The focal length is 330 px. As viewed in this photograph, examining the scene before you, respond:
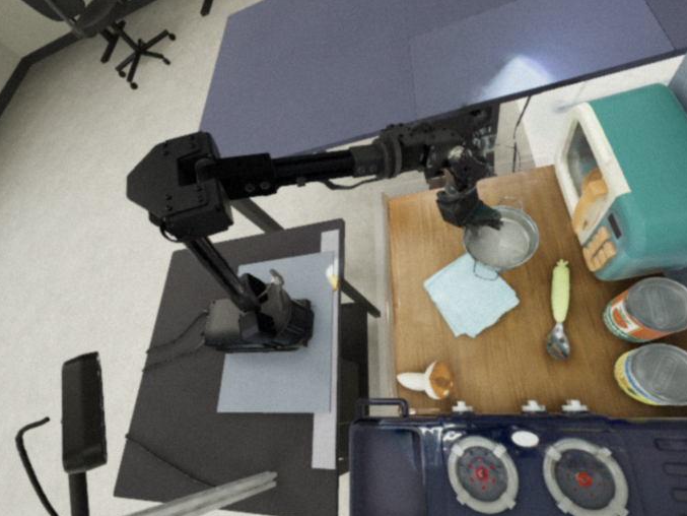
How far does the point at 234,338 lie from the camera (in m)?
0.586

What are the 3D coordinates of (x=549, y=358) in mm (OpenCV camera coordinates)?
(297, 144, 462)

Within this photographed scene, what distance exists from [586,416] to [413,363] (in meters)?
0.230

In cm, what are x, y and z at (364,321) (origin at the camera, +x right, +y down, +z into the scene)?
(7.5, 21.8, 111.9)

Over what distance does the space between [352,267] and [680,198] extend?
3.718 feet

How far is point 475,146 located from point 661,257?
25.1cm

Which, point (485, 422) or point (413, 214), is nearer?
point (485, 422)

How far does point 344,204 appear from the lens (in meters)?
1.574

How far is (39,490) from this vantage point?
0.903 feet

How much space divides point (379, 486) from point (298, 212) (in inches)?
52.97

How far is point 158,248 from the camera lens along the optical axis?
6.431 ft

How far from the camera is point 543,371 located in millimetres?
458

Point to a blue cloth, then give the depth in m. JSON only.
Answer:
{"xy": [450, 293], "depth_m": 0.545}

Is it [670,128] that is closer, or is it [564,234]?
[670,128]

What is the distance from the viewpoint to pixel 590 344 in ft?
1.475

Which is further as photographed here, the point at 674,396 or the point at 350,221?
the point at 350,221

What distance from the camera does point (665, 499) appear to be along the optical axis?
338 mm

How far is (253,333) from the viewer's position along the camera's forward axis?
478mm
